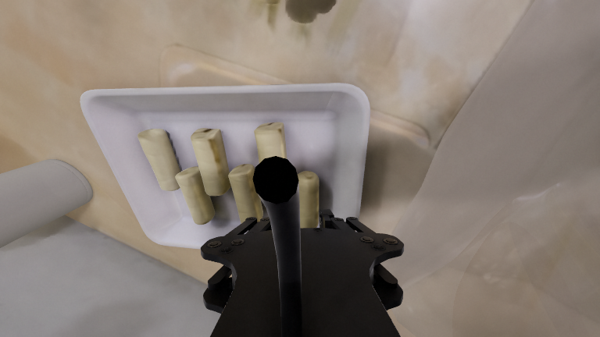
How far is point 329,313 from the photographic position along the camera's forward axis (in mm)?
48

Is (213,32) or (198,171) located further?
(198,171)

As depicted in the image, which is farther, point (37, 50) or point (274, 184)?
point (37, 50)

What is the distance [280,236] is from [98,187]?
34.6 cm

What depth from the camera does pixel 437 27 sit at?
132 millimetres

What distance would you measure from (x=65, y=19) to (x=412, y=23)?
0.928ft

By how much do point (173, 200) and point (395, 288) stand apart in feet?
0.82

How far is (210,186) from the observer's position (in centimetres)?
19.0

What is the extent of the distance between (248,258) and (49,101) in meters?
0.30

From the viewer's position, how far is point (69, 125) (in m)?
0.21

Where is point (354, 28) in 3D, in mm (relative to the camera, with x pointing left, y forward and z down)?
(-39, 139, -101)

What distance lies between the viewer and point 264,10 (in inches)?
5.59

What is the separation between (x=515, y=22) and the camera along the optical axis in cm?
12.5

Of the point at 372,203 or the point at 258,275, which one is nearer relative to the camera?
the point at 258,275

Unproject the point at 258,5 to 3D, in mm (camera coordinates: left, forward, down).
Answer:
(31, 141, -120)

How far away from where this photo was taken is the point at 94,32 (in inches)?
6.55

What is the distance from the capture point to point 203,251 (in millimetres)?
81
